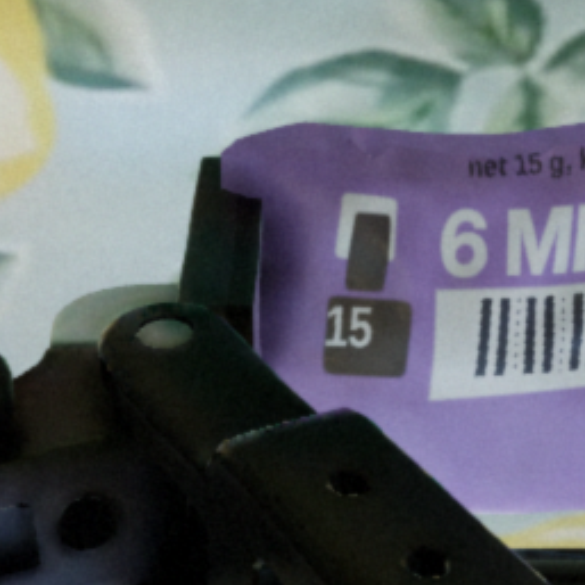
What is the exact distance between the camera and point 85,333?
0.434 feet

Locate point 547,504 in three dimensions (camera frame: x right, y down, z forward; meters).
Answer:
(0.030, 0.025, 0.175)

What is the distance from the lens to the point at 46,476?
0.386 feet

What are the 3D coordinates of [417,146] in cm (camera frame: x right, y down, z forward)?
(1.3, -1.5, 14.8)

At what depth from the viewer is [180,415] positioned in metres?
0.111

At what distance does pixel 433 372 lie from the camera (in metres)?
0.157

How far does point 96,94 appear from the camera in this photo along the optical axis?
0.906ft

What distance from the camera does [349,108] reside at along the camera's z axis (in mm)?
278

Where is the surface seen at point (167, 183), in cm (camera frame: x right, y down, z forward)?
(-2.5, -2.2, 28.6)

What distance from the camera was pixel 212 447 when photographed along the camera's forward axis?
108 mm

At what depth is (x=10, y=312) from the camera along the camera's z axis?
0.987 ft

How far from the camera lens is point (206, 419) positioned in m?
0.110
